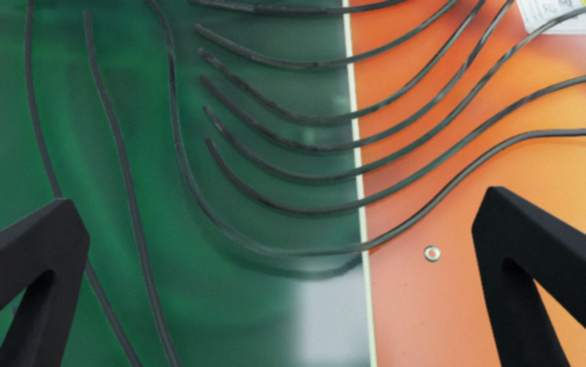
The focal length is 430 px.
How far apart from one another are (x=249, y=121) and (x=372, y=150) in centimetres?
6.3

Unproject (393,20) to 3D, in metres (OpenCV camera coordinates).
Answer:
(0.059, -0.096, 0.251)

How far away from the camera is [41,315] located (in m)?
0.083

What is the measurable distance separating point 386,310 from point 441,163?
7.7 cm

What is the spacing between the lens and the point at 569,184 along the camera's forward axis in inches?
7.96

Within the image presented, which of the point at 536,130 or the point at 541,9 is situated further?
the point at 541,9

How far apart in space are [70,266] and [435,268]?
144mm

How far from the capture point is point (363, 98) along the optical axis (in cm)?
22.5

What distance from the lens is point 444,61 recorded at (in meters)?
0.236

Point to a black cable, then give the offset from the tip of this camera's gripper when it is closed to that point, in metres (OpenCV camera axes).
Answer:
(580,131), offset (0.142, -0.031, 0.110)

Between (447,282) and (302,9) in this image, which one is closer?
(447,282)

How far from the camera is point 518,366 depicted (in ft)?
0.260

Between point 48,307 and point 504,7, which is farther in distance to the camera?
point 504,7

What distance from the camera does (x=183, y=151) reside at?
0.195m

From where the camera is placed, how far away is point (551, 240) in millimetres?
68

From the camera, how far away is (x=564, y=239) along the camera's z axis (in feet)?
0.218

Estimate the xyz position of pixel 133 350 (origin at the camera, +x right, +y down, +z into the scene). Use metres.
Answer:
(-0.062, 0.065, 0.166)

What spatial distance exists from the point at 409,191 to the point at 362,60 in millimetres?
80
